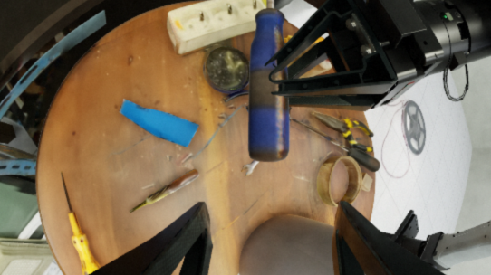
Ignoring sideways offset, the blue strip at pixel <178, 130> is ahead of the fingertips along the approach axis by 17 cm.
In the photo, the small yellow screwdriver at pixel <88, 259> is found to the left of the gripper.
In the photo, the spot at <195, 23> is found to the left of the gripper.
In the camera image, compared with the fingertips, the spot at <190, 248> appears lower.
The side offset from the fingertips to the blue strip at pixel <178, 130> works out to 11 cm to the left.
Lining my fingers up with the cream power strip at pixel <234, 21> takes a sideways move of 5 cm to the left.
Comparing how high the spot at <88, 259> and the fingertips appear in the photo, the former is lower.
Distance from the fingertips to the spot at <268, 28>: 12 cm.
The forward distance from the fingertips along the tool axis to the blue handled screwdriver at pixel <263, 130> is 5 cm.
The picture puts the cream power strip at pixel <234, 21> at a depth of 27 cm.
